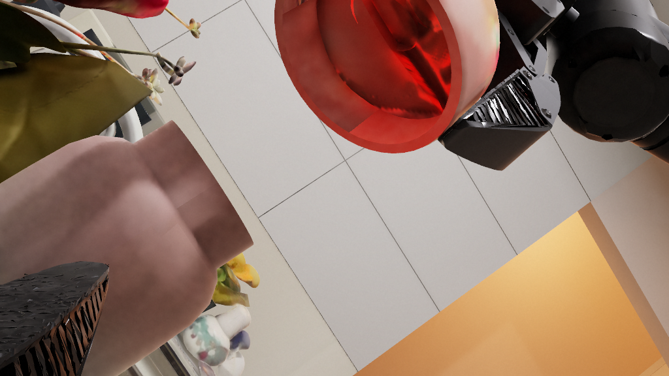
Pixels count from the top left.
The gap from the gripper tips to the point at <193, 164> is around 11.8 cm.
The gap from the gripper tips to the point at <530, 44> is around 23.1 cm.
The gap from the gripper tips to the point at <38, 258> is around 12.0 cm.
